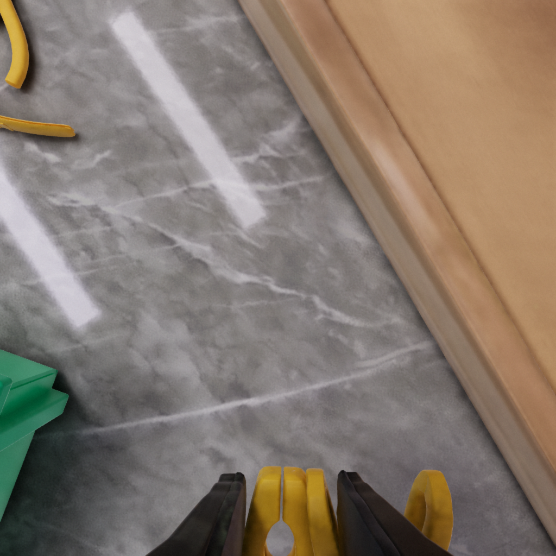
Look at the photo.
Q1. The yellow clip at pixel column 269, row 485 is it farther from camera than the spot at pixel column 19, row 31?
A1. nope

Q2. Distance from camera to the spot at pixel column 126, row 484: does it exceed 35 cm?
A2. nope

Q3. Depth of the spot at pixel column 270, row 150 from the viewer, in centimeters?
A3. 23.6 cm or so.

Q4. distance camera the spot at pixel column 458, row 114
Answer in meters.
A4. 0.232 m, roughly.

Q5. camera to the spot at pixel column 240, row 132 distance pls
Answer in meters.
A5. 0.235 m.

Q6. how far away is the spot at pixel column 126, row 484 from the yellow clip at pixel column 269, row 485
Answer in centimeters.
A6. I'd say 15.1 cm.

